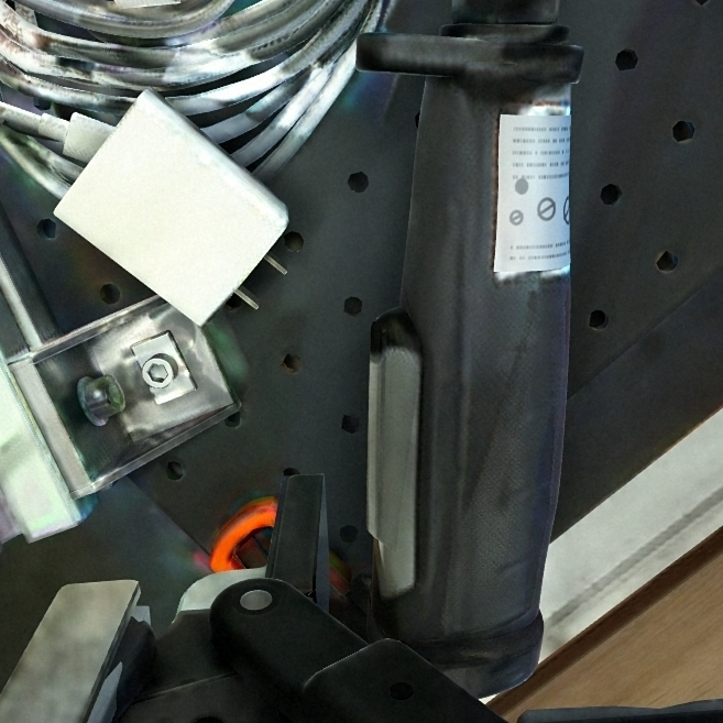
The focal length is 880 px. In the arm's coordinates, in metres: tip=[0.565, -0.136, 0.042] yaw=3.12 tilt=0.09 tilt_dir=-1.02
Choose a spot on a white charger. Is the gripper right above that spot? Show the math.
White charger: pixel (153, 200)
Spot straight below the gripper: (497, 420)
Gap right in the picture ~ -0.080 m
Gap up in the picture ~ 0.057 m
Picture right, in the arm's axes = (cos(yaw), sin(yaw)) = (cos(3.12), sin(3.12)) = (-1.000, 0.022)
Picture up, in the arm's axes = (-sin(yaw), cos(yaw)) = (-0.022, -1.000)
Move = gap right * picture right + gap up * picture up = -0.080 * (-1.000, 0.022) + 0.057 * (-0.022, -1.000) = (0.079, -0.059) m
Target = tip + move = (0.565, -0.136) + (0.079, -0.059) = (0.644, -0.195) m
Distance to move = sqrt(0.079**2 + (-0.059)**2) = 0.099 m
Lined up (within 0.02 m)? 0.099 >= 0.02, so no
